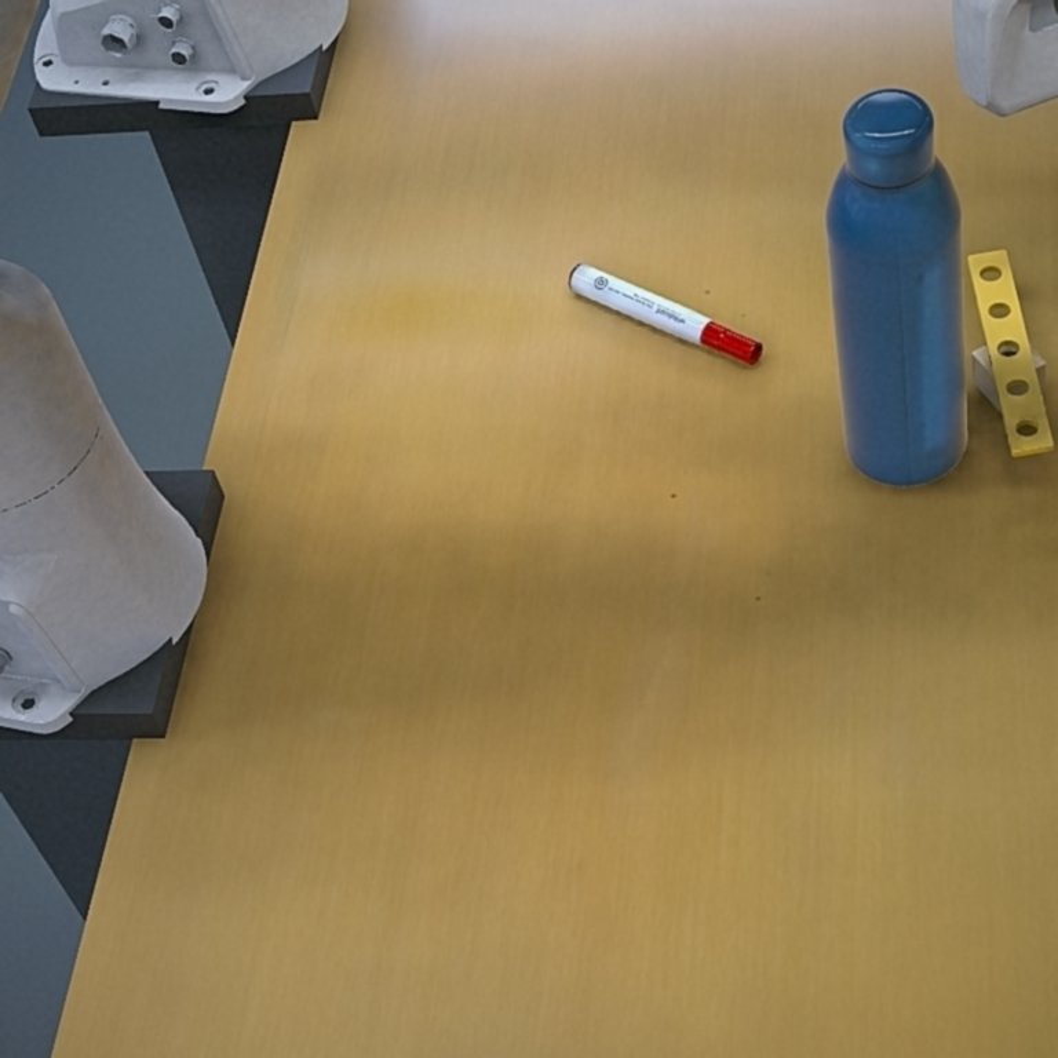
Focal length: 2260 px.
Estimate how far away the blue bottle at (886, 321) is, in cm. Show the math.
Actual size ≈ 6.7 cm
Edge pixels: (834, 326), (964, 316)
Size in the image = √((964 - 834)² + (326 - 316)²) = 130 px
Distance = focal length · actual size / size in the image = 2260 · 6.7 / 130 = 116.5 cm
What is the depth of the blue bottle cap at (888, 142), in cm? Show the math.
Actual size ≈ 4.9 cm
Edge pixels: (888, 88), (888, 189)
Size in the image = 189 - 88 = 101 px
Distance = focal length · actual size / size in the image = 2260 · 4.9 / 101 = 109.6 cm
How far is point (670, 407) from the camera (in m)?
1.320
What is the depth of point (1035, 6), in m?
1.142
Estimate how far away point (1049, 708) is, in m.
1.150
